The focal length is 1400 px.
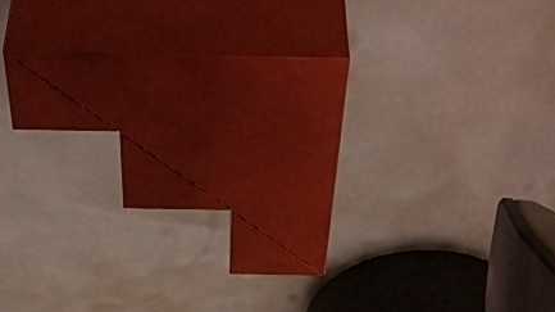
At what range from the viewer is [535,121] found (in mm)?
248

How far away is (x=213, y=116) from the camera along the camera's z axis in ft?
0.55

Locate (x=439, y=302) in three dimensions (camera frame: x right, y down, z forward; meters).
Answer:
(0.030, 0.027, 0.264)

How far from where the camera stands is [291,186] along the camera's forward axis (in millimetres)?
177

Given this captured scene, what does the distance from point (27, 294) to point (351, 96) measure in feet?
0.27

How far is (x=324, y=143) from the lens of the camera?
172 millimetres

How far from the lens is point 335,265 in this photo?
275 mm

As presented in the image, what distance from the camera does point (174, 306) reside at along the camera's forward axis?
0.933 feet

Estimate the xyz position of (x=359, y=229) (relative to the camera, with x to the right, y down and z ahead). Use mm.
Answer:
(16, 14, 268)

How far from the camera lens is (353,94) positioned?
24.2 cm

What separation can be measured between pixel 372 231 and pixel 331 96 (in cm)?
10.5

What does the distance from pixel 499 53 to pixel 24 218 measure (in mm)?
94

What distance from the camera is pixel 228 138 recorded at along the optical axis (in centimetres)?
17.1

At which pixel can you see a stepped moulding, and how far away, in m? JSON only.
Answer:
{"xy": [154, 8], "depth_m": 0.166}
